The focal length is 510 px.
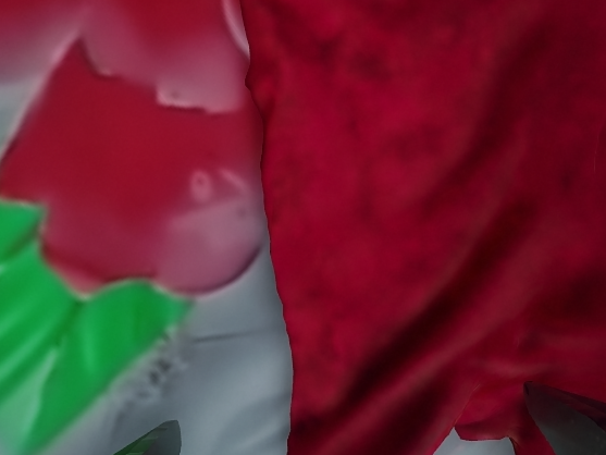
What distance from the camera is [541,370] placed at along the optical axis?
15.3cm

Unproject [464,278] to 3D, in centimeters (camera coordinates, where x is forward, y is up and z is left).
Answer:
(14.3, -1.4, -4.5)

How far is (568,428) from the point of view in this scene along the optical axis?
4.03 inches

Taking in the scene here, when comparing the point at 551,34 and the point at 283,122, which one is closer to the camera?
the point at 283,122

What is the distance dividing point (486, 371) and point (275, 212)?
0.244ft

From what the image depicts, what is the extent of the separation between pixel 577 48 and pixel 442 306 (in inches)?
3.44

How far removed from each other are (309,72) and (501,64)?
0.198ft

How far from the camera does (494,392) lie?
0.153m

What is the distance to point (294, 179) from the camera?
0.130 meters

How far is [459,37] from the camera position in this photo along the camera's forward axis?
139 mm

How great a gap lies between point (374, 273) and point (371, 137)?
3.7cm

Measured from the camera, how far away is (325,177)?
0.437 feet

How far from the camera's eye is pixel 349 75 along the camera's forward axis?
0.134m

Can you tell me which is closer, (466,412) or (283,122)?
(283,122)

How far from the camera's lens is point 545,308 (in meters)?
0.153

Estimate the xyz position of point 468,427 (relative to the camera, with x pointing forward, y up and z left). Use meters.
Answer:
(0.161, -0.063, -0.053)

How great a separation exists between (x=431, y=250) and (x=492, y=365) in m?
0.036

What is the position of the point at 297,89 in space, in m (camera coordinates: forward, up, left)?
(0.129, 0.035, 0.001)

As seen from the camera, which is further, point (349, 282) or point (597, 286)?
point (597, 286)

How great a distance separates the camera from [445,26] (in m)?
0.138

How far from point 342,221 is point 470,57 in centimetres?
5.8
